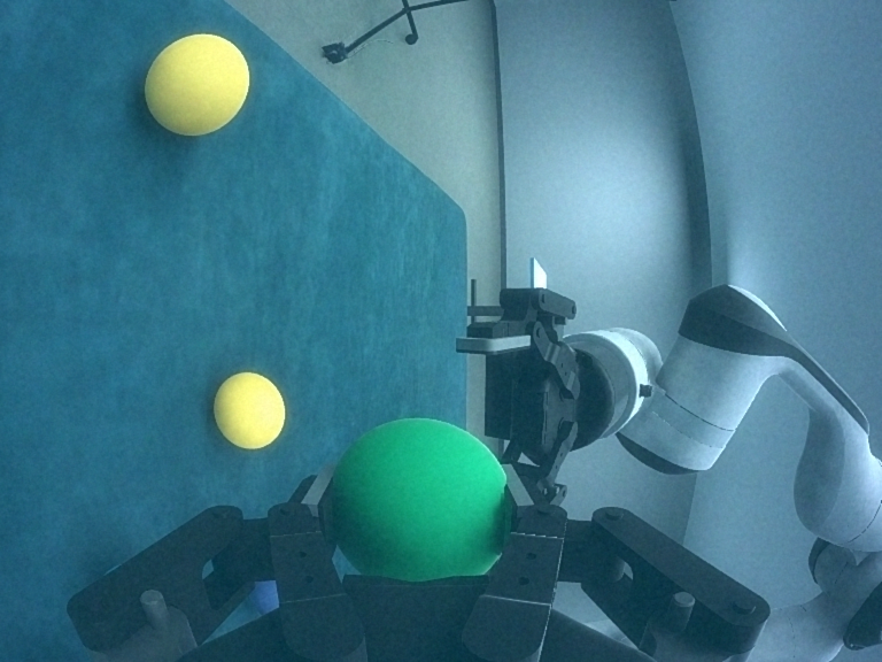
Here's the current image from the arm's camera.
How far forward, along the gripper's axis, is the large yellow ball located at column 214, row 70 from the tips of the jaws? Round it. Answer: around 3 cm
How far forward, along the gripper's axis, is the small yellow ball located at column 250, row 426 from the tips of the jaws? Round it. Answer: around 9 cm
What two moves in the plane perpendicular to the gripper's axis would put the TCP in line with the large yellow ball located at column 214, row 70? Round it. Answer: 10 cm left, 19 cm up
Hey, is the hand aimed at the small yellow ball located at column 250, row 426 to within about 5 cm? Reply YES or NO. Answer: NO
